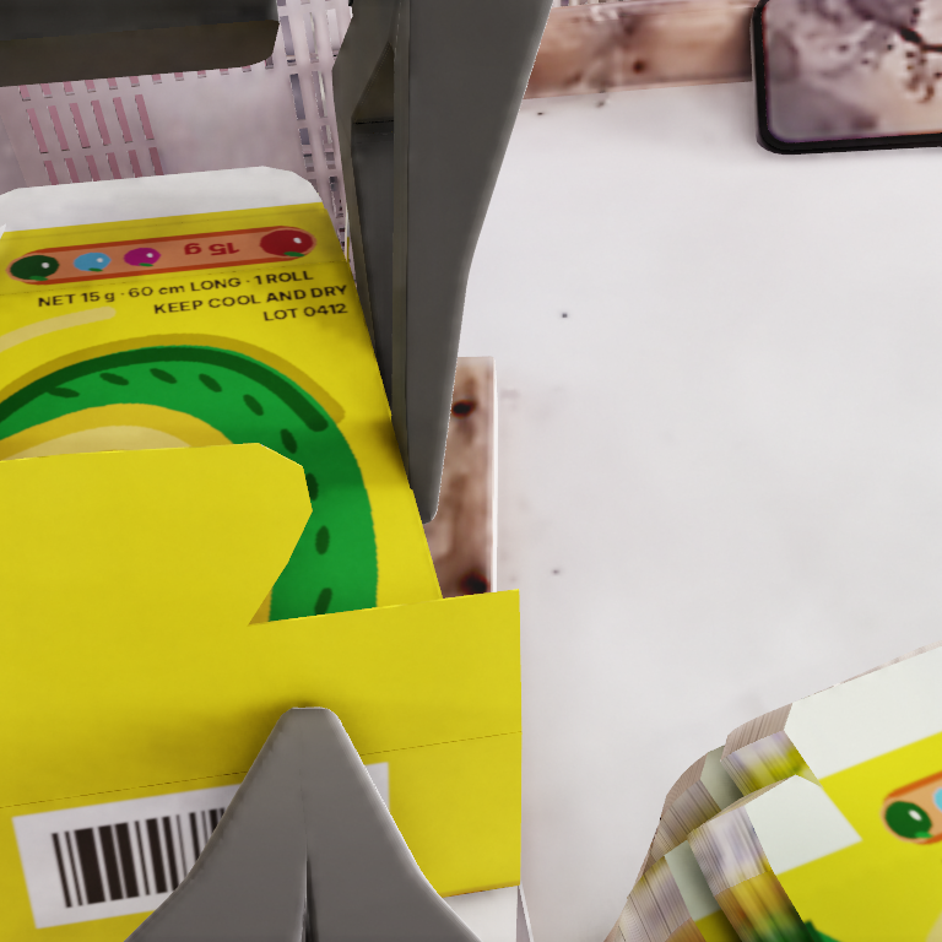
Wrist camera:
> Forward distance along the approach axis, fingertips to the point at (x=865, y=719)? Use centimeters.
Still 8.6 cm.
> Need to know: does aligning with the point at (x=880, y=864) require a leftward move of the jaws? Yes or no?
No.
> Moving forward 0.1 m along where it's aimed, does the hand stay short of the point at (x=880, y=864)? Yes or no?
No.
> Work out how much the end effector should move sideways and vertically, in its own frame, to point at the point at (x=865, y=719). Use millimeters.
Shift 96 mm to the right and 68 mm down.
